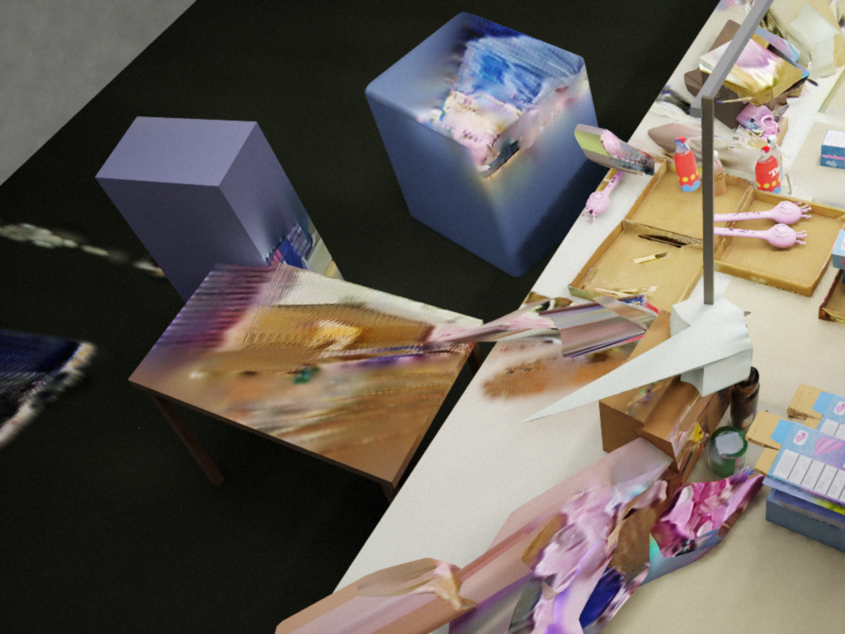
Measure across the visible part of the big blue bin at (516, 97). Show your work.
True size ≈ 101.8 cm
Opposite edges: (428, 226), (540, 40)
Apparent size = √((540 - 428)² + (226 - 40)²) = 217 px
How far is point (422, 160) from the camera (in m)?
4.74
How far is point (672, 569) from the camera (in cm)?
291.2
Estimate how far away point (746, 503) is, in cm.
297.4
